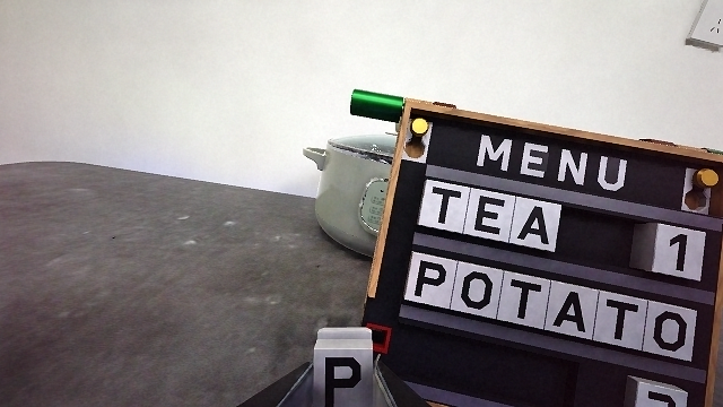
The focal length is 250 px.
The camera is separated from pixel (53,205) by 0.33 m.
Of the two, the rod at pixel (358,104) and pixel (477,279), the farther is the rod at pixel (358,104).
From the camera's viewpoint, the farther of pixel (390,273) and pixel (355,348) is pixel (390,273).
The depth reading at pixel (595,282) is 0.12 m.
